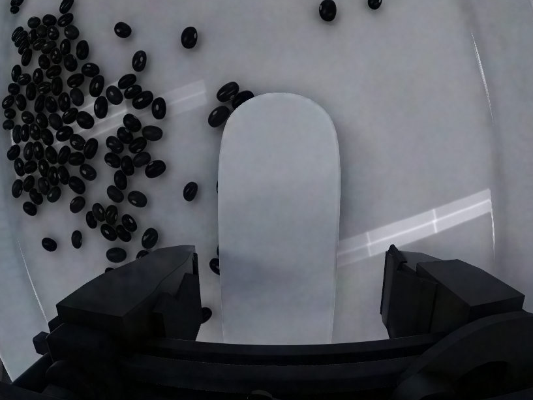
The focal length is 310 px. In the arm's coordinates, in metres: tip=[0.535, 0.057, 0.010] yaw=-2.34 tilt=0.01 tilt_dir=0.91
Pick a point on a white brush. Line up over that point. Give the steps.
White brush: pixel (258, 299)
Where the gripper would land: (290, 280)
Error right in the image ≈ -0.010 m
Error up in the image ≈ -0.007 m
Image right, in the arm's axes = (cos(yaw), sin(yaw)) = (cos(-2.34), sin(-2.34)) = (-0.696, -0.718)
Image up, in the arm's axes = (-sin(yaw), cos(yaw)) = (0.718, -0.696)
Move = error right * image right + error up * image up = -0.010 * (-0.696, -0.718) + (-0.007) * (0.718, -0.696) = (0.002, 0.012) m
Target = tip + move = (0.535, 0.057) + (0.002, 0.012) = (0.537, 0.069) m
Distance to move = sqrt(0.002^2 + 0.012^2) = 0.012 m
Lined up before the move (within 0.02 m)? 0.012 < 0.02, so yes
